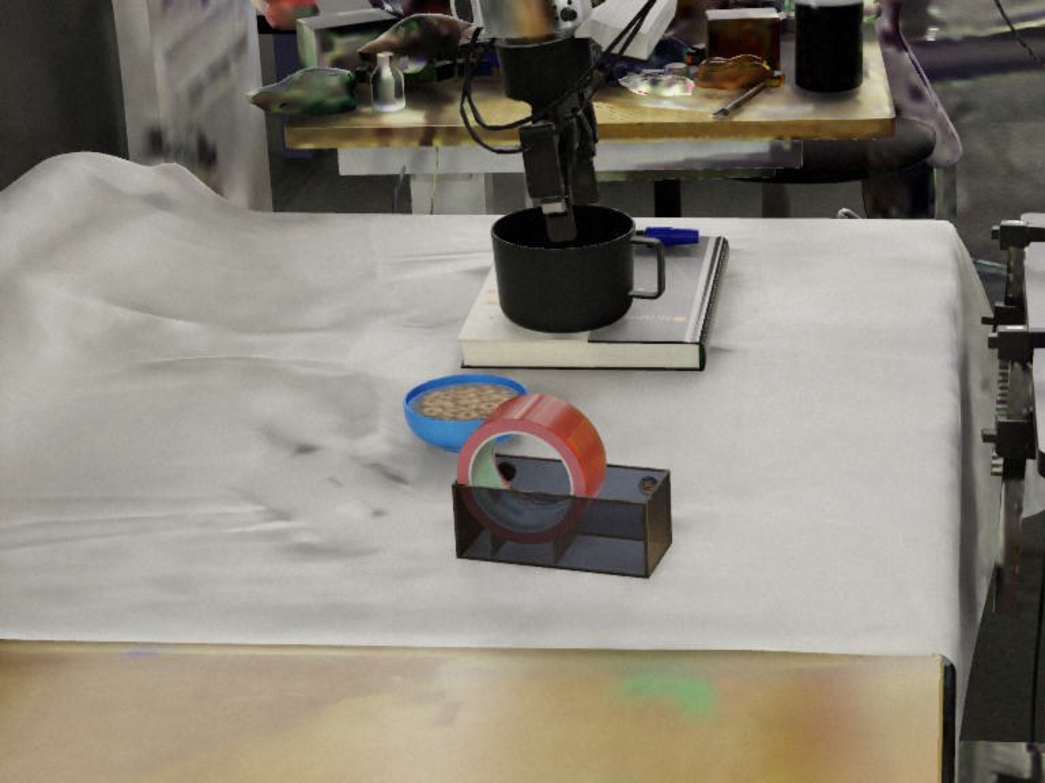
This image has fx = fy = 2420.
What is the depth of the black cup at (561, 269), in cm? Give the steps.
True size ≈ 14.7 cm
Opposite edges: (495, 274), (665, 262)
Apparent size = √((665 − 495)² + (274 − 262)²) = 170 px
Distance = focal length × true size / apparent size = 2420 × 14.7 / 170 = 209.3 cm
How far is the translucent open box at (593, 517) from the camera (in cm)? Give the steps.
True size ≈ 15.8 cm
Opposite edges: (453, 504), (671, 525)
Apparent size = √((671 − 453)² + (525 − 504)²) = 219 px
Distance = focal length × true size / apparent size = 2420 × 15.8 / 219 = 174.6 cm
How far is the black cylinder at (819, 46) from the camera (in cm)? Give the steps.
True size ≈ 7.4 cm
Opposite edges: (794, 46), (862, 46)
Apparent size = 862 − 794 = 68 px
Distance = focal length × true size / apparent size = 2420 × 7.4 / 68 = 263.4 cm
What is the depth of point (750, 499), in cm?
183.0
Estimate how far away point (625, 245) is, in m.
2.07
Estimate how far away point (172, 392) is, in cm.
205.6
